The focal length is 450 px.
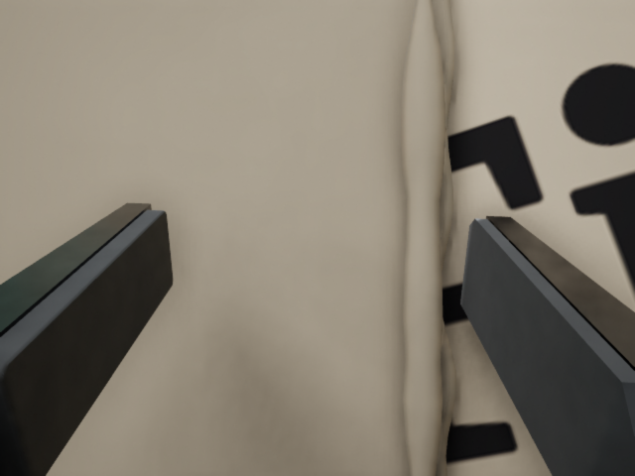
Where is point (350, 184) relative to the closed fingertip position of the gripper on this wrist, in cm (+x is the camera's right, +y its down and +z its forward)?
(0.7, -1.3, 1.3)

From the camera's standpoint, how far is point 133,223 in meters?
0.07

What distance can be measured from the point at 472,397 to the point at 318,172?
5.3cm

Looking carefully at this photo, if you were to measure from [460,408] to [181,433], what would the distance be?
58mm

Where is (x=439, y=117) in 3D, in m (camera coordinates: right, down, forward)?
(0.022, -0.022, 0.084)

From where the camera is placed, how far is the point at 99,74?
11.2 centimetres

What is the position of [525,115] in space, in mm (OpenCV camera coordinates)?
(40, -23, 87)

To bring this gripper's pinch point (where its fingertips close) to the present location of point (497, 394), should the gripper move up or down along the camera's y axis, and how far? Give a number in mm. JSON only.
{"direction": "down", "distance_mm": 26}

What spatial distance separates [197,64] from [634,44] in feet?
0.29

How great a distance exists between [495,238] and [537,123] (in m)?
0.03

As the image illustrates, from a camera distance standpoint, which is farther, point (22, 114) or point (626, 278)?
point (22, 114)

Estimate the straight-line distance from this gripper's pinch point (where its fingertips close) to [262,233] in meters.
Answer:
0.02

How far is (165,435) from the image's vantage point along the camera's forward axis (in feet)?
0.32

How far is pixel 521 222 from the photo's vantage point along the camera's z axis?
8.5 centimetres

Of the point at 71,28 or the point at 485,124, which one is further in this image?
the point at 71,28

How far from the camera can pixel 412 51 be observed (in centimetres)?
8.7

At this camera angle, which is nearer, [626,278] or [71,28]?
[626,278]

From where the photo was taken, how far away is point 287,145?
97mm

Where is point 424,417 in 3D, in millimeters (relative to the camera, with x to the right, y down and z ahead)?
(19, 31, 79)

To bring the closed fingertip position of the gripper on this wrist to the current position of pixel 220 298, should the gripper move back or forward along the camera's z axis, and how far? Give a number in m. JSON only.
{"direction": "forward", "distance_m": 0.018}

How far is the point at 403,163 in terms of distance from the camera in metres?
0.09

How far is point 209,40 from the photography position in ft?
0.34

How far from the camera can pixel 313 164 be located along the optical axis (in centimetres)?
9.4

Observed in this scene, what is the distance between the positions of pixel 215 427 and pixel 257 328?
2.3cm

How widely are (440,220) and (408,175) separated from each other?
1.1cm
